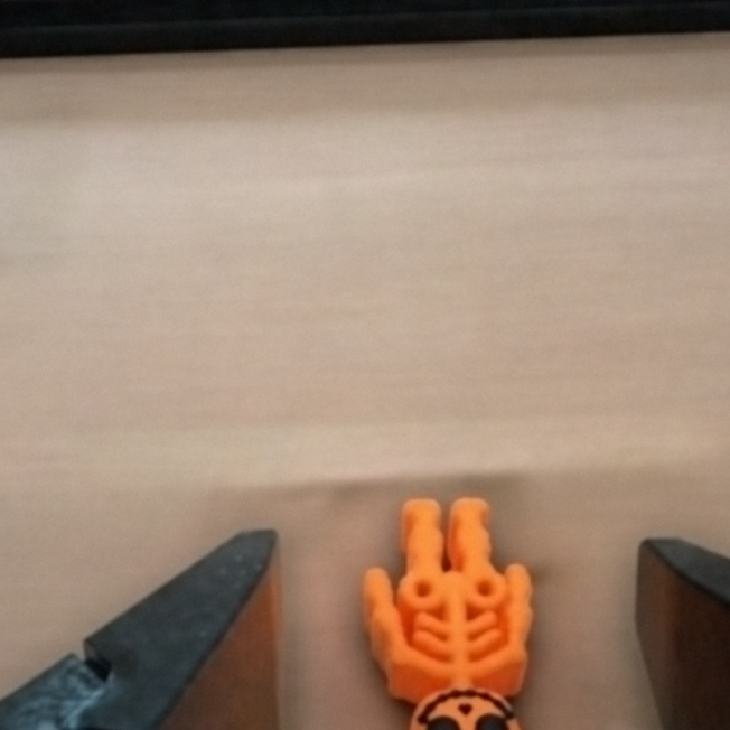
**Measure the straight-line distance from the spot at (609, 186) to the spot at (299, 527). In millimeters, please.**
88mm

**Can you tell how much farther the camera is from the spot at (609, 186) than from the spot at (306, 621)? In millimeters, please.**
57mm

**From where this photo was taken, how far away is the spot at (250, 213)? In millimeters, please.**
173mm

